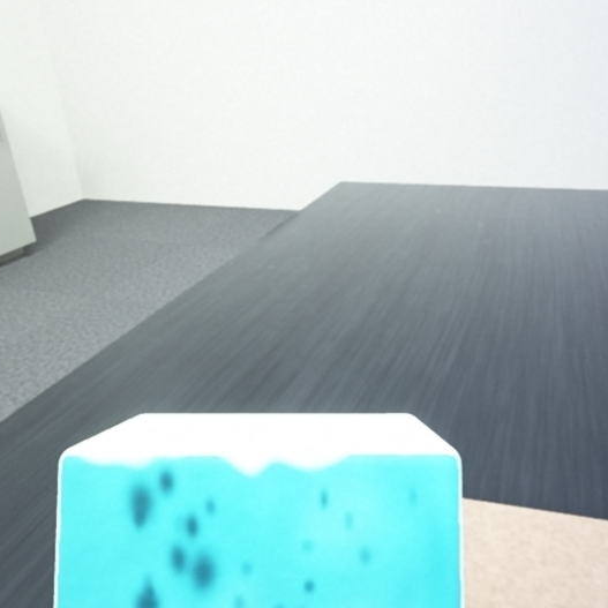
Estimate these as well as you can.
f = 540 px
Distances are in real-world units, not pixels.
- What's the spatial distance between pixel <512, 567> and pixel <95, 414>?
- Estimated: 26.4 centimeters.
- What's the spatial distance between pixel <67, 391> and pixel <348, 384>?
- Estimated: 19.1 centimeters.
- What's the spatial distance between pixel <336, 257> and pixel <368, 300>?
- Estimated: 11.4 centimeters.
